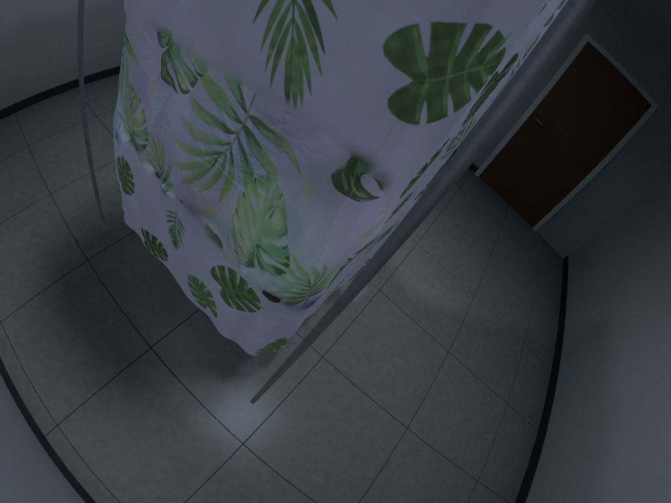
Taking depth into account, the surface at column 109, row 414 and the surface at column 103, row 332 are fifteen inches apart.
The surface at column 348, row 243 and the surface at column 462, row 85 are sixteen inches apart.
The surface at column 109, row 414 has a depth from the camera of forty-two inches.
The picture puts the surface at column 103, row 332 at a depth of forty-nine inches.
